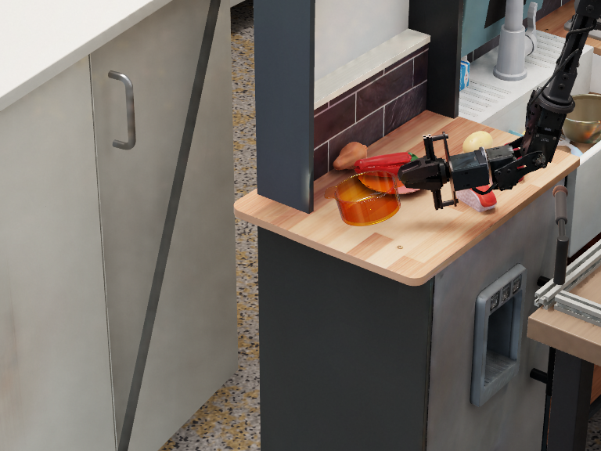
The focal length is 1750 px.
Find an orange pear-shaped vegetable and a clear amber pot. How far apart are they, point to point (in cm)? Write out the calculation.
Orange pear-shaped vegetable: pixel (355, 154), depth: about 227.4 cm
Clear amber pot: pixel (376, 187), depth: about 218.6 cm
Gap in the image plane: about 5.3 cm
Depth gap = 227.4 - 218.6 = 8.8 cm
Distance = sqrt(gap in the image plane^2 + depth gap^2) = sqrt(5.3^2 + 8.8^2) = 10.3 cm
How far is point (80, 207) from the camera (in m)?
2.256
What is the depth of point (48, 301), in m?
2.244
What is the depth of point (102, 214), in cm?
234.4
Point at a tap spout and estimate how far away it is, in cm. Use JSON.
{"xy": [516, 19], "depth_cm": 250.0}
